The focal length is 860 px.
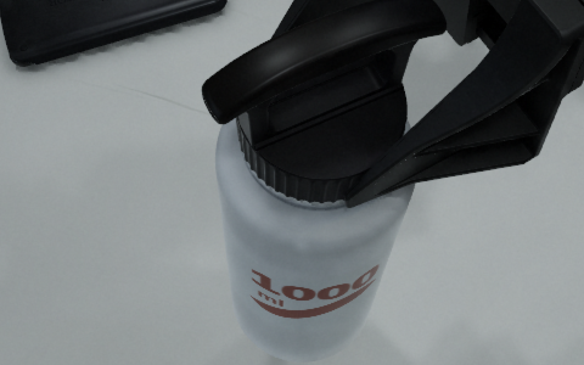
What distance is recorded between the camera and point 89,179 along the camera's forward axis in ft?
2.298

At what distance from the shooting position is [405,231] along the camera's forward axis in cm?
66.1

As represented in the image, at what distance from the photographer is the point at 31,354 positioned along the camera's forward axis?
0.651m

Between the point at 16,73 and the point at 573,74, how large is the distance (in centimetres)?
57.1

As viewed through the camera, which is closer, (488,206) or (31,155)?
(488,206)

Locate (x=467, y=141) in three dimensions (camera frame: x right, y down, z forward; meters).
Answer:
(0.067, -0.015, 0.324)

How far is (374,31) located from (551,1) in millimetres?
65

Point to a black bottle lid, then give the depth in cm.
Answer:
(316, 86), 33.9 cm

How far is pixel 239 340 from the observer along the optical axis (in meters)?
0.641

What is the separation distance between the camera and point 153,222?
2.237 ft

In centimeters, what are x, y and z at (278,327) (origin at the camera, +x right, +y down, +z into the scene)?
(-0.8, 8.1, 47.3)

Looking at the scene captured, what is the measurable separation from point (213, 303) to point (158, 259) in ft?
0.187

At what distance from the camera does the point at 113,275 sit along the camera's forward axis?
0.668 metres

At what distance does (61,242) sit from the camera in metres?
0.682

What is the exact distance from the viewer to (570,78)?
28.3 centimetres

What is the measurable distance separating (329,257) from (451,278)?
29.9cm

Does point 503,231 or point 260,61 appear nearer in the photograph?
point 260,61

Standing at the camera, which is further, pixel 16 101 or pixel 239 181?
pixel 16 101
